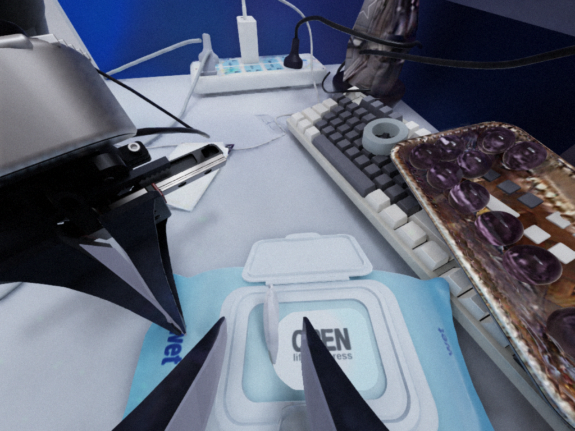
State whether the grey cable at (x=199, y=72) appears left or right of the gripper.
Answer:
Hmm, left.
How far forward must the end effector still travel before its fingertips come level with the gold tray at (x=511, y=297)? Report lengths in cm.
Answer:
Still 2.6 centimetres.
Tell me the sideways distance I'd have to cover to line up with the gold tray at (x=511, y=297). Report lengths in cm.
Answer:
Estimate: 15.5 centimetres to the right.
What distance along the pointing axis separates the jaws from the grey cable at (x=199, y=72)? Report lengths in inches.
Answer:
13.7 inches from the fingertips.
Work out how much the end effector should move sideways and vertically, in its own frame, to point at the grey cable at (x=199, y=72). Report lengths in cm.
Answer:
Move the gripper 13.7 centimetres to the left and 20.2 centimetres up.
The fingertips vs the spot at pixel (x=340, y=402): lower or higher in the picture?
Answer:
In the picture, the fingertips appear higher than the spot at pixel (x=340, y=402).
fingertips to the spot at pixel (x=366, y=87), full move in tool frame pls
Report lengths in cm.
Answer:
In the gripper frame, the offset from the fingertips to the spot at pixel (x=366, y=87) is 15.5 centimetres to the right, 17.6 centimetres up and 32.5 centimetres forward.
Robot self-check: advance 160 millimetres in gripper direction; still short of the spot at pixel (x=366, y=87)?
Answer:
Yep.
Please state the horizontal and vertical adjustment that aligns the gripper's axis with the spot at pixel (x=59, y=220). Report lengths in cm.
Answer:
In the gripper's frame, pointing the fingers straight at the spot at pixel (x=59, y=220) calls for a shift of 10.6 centimetres to the left and 4.7 centimetres up.
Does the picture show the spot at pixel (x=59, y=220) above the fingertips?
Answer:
Yep.
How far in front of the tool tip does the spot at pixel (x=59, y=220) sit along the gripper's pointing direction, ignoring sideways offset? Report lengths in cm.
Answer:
About 2.4 centimetres, forward only.
